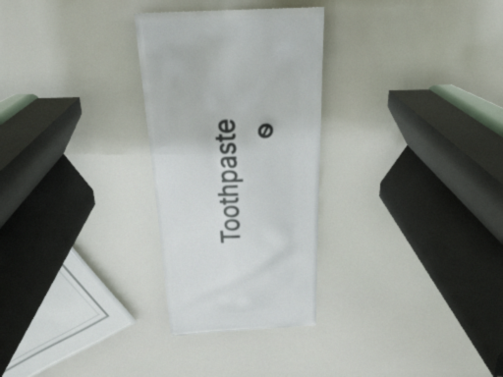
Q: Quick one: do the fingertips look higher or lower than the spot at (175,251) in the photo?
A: higher
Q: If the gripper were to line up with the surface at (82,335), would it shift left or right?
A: left
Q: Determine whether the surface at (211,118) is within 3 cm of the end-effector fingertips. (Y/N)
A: Y
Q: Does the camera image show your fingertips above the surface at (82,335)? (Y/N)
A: Y
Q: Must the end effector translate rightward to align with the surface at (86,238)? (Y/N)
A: N
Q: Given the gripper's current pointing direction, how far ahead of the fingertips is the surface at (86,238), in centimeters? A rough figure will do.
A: 2 cm
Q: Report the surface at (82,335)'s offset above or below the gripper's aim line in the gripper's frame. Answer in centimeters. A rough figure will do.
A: down: 6 cm
